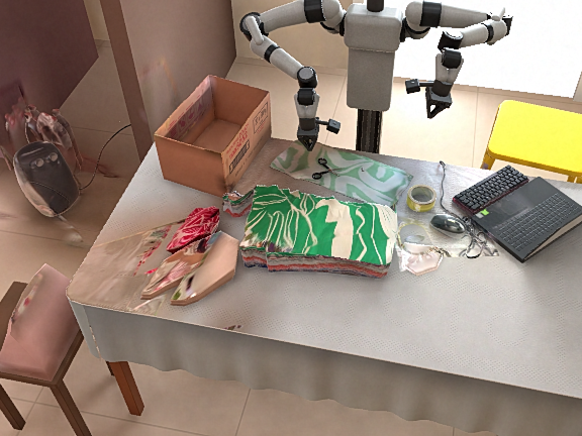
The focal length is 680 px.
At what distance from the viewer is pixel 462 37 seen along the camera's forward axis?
198.7 cm

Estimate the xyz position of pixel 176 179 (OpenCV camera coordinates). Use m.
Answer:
(-0.420, -0.143, 2.516)

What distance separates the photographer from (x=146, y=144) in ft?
11.19

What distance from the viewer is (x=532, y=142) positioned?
2.58 metres

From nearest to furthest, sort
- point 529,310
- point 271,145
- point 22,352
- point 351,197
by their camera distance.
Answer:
1. point 529,310
2. point 22,352
3. point 351,197
4. point 271,145

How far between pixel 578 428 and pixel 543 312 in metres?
0.35

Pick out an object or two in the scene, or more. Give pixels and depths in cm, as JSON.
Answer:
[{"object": "black keyboard", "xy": [485, 194], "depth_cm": 240.0}, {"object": "black laptop", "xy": [528, 235], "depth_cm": 227.7}, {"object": "brown cardboard box", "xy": [211, 147], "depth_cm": 265.7}, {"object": "yellow stool", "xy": [540, 128], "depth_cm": 263.4}]

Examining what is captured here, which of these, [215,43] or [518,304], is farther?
[215,43]

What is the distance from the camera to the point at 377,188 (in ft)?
8.14

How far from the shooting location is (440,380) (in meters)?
1.99

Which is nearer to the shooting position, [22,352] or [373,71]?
[22,352]

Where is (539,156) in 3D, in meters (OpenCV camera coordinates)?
(0.935, -0.231, 2.517)

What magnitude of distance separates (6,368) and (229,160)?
1.03 metres

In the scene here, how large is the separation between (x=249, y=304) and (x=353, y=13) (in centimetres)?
104.4

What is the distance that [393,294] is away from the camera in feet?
7.05

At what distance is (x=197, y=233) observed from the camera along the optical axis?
89.35 inches

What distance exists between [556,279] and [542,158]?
0.55 meters

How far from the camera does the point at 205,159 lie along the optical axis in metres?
2.37
